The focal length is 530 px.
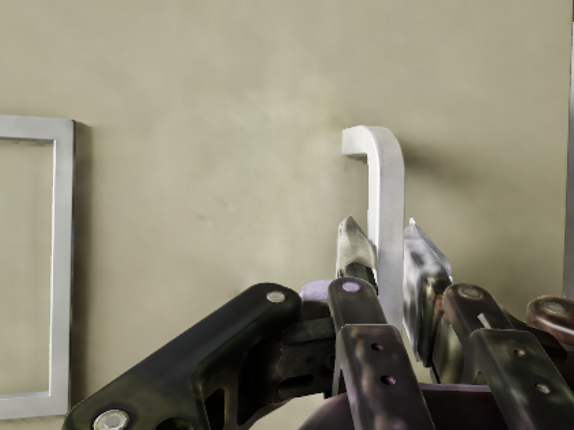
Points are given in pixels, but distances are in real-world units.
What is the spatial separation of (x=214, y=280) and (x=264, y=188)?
0.114 ft

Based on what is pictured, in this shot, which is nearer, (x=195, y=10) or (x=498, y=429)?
(x=498, y=429)

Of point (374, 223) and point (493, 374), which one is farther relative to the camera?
point (374, 223)

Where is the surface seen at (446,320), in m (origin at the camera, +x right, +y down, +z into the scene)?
(0.038, 0.025, 0.126)

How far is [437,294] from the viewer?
0.131 meters

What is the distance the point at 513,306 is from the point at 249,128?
0.404 feet

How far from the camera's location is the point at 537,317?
12.0 cm

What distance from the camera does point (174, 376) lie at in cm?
9.3

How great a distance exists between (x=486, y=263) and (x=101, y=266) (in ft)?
0.454

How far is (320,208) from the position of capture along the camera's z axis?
0.183 metres

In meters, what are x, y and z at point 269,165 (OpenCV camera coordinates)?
(-0.006, -0.017, 0.177)

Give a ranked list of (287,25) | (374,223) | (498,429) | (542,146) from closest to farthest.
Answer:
(498,429) < (374,223) < (287,25) < (542,146)

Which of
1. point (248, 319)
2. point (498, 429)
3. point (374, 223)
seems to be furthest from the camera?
point (374, 223)

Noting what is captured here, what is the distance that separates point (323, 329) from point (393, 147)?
0.222 ft

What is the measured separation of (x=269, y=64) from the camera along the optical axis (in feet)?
0.579

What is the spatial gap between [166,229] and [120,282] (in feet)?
0.071

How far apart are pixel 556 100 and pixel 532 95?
0.46 inches

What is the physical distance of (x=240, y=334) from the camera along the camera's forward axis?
0.350 ft

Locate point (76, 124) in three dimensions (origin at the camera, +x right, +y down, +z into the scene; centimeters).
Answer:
(-6.3, -2.7, 16.1)

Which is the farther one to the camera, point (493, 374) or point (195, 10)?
point (195, 10)

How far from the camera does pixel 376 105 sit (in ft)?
0.614

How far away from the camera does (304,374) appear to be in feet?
0.376

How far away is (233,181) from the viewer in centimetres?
17.4
